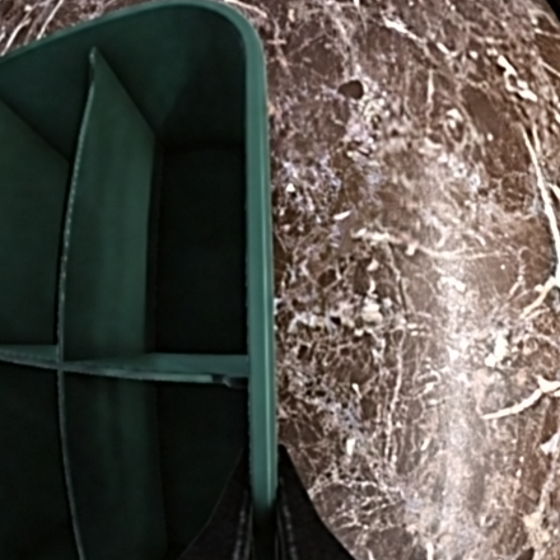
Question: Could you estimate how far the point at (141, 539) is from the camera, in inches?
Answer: 4.7 in

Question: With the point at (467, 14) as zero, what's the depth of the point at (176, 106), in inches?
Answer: -2.8 in

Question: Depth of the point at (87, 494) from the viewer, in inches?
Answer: 3.6 in

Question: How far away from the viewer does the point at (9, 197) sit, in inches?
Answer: 5.0 in

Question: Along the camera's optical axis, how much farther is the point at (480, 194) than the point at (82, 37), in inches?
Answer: 3.7 in

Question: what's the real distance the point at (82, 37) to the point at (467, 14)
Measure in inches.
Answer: 11.2 in

